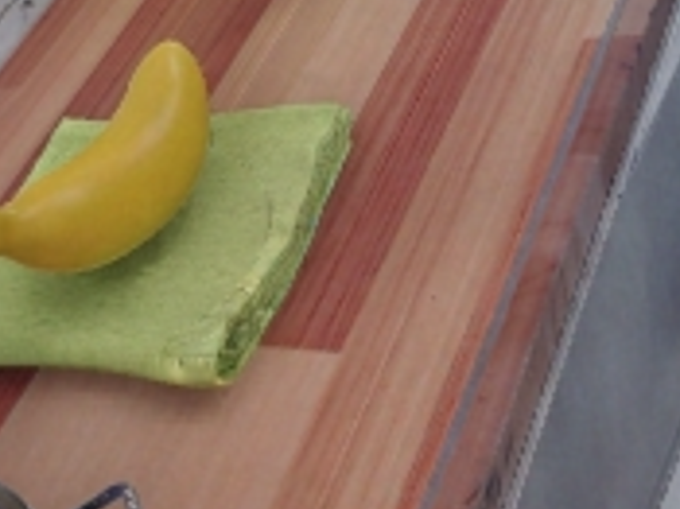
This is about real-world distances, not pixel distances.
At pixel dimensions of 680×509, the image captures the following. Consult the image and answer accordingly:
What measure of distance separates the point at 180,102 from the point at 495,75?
8.8 cm

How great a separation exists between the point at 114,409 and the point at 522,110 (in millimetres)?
133

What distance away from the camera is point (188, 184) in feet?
1.201

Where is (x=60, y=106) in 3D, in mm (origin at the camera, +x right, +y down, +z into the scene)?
(-95, -50, 453)

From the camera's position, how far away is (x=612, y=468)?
1.166 ft

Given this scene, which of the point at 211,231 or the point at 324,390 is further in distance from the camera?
the point at 211,231

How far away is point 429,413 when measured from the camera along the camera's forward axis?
0.299 m

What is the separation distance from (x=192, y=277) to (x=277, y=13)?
12.7cm

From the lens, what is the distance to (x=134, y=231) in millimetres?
350

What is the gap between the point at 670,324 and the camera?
0.379 meters

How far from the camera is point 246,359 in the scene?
328 millimetres

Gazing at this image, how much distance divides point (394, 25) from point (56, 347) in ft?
0.479

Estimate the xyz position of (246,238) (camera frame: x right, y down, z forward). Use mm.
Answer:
(-25, -4, 354)

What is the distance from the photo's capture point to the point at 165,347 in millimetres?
327

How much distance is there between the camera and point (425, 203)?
1.143 ft
